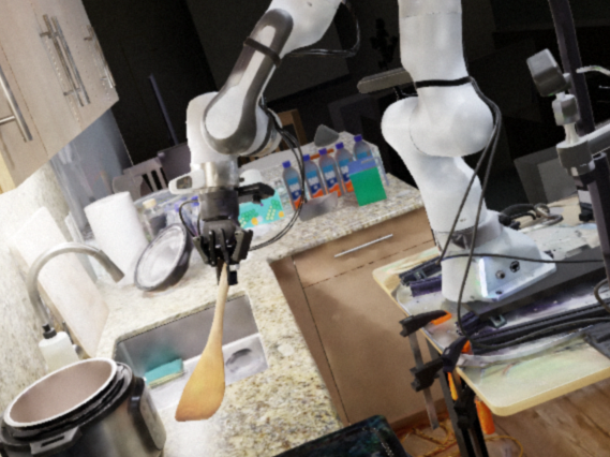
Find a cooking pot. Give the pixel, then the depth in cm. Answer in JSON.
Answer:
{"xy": [93, 378], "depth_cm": 128.4}

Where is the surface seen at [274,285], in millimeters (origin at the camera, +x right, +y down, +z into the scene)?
(-84, 161, 1921)

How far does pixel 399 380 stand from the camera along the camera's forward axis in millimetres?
2403

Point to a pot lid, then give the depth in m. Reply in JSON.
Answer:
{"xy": [169, 253], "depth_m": 2.200}

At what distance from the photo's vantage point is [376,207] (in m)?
2.299

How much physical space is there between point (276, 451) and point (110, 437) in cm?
28.0

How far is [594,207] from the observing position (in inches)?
38.90

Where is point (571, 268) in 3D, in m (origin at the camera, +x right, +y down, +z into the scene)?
(0.508, 0.076, 1.305)

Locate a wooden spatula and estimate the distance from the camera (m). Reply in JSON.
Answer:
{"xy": [205, 401], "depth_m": 1.210}

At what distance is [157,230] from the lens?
2.433 m

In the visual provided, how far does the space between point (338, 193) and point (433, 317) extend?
1.251 metres

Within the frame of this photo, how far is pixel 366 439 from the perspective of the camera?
41.63 inches

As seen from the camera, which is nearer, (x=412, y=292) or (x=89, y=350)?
(x=412, y=292)

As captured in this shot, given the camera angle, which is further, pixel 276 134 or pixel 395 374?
pixel 395 374

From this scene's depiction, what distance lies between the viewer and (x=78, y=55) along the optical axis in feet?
6.090

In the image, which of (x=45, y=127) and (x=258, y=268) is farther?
(x=258, y=268)

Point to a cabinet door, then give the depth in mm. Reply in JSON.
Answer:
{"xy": [8, 19], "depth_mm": 1203}

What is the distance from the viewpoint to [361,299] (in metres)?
2.296

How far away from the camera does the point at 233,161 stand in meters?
1.273

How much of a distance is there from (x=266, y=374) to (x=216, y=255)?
12.74 inches

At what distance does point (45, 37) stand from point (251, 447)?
0.967 m
